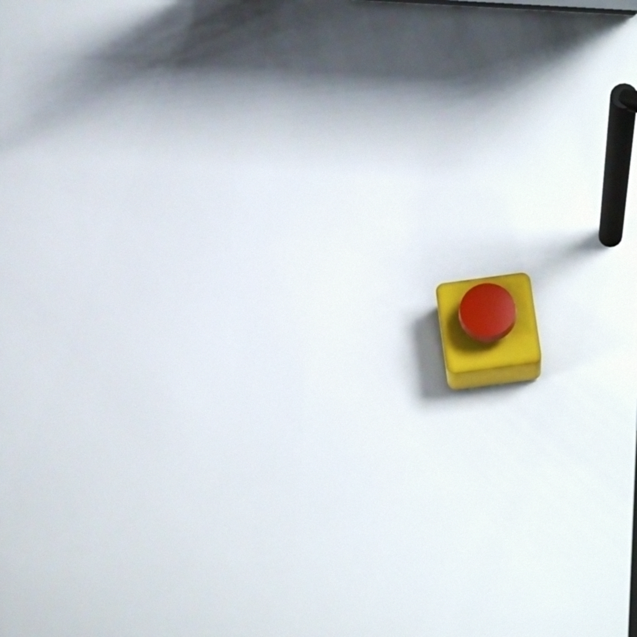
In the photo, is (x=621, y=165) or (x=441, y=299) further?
(x=441, y=299)

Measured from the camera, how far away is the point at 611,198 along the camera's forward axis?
1785mm

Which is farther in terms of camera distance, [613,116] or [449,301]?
[449,301]

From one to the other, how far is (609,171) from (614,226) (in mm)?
111

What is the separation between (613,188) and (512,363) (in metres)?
0.150

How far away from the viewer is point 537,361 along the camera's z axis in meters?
1.815

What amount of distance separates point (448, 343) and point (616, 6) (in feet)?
0.991

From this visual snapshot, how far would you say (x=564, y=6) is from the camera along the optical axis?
1933mm

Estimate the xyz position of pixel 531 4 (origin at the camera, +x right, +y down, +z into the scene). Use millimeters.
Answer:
(165, -243, 1930)

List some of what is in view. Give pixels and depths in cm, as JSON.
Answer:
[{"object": "stop button box", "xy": [506, 316], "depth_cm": 179.1}]

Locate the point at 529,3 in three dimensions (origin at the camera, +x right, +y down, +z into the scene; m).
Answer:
(0.162, -0.243, 1.922)

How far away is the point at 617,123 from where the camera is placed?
64.69 inches

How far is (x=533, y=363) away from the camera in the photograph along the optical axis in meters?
1.815

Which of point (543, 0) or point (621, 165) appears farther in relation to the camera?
point (543, 0)

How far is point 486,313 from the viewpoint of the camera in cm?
179.1

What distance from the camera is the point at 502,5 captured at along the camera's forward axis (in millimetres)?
1942

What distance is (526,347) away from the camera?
71.39 inches

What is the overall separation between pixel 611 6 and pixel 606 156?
233mm
